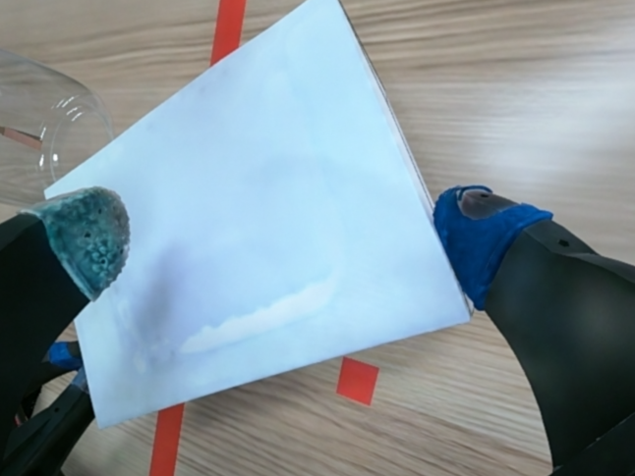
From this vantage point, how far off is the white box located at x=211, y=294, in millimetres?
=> 135
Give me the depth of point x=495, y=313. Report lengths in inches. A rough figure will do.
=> 4
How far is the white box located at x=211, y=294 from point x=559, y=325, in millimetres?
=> 104
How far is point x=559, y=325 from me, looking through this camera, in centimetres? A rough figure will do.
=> 8
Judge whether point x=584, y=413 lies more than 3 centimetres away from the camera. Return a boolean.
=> true
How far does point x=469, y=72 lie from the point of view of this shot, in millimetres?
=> 180
